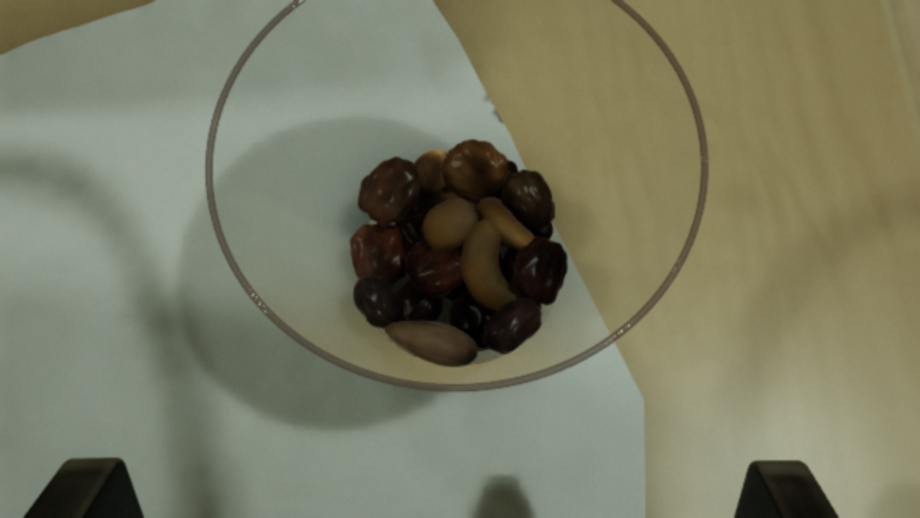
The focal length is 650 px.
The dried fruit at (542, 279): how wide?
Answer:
About 1.3 centimetres
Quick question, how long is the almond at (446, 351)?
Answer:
About 2.3 centimetres
